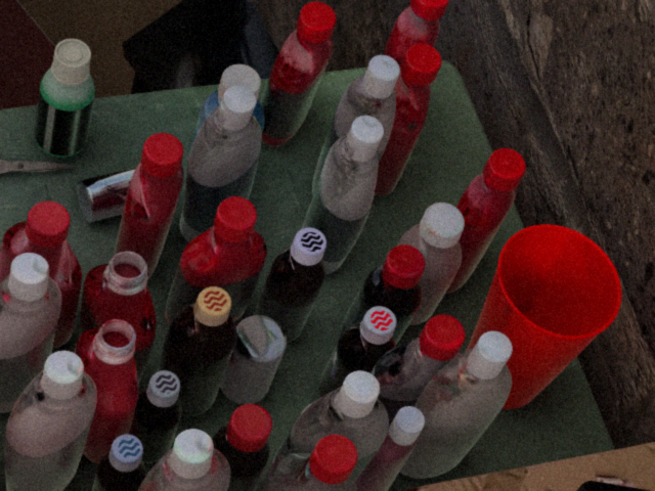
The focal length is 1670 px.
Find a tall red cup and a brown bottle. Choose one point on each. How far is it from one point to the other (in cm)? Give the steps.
Tall red cup: at (562, 267), depth: about 134.6 cm
Brown bottle: at (210, 353), depth: about 124.1 cm
Offset across the image: about 28.4 cm
Depth offset = 134.6 - 124.1 = 10.5 cm
Straight-line distance = sqrt(offset across the image^2 + depth offset^2) = sqrt(28.4^2 + 10.5^2) = 30.3 cm
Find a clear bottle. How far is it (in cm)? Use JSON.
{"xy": [475, 384], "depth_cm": 122.4}
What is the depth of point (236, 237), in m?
1.257
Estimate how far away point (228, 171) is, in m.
1.324
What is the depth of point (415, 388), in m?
1.263
